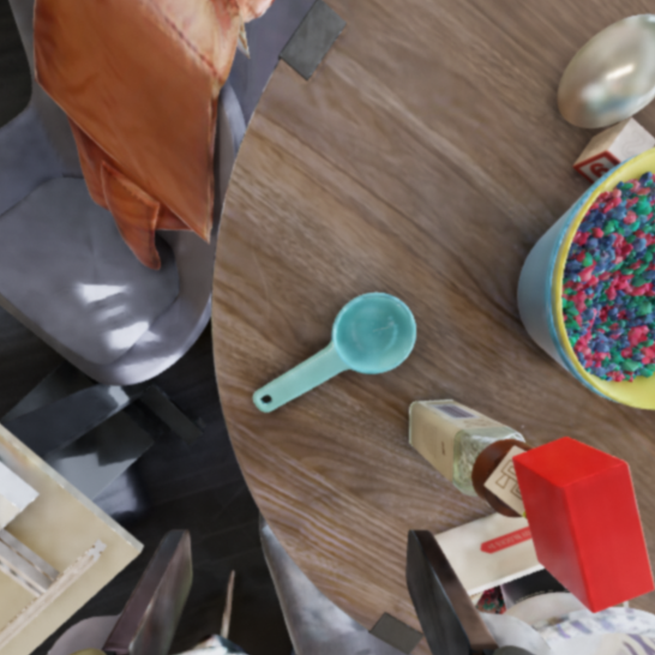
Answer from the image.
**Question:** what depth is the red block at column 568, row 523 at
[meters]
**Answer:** 0.132

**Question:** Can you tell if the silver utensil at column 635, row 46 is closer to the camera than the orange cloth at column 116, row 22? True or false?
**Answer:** true

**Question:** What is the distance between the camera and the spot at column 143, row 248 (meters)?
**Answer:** 0.755

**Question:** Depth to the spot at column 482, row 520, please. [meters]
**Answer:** 0.309

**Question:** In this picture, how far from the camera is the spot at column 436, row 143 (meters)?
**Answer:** 0.289

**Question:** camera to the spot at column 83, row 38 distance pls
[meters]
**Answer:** 0.486

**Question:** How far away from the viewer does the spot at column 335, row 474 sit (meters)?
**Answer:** 0.284

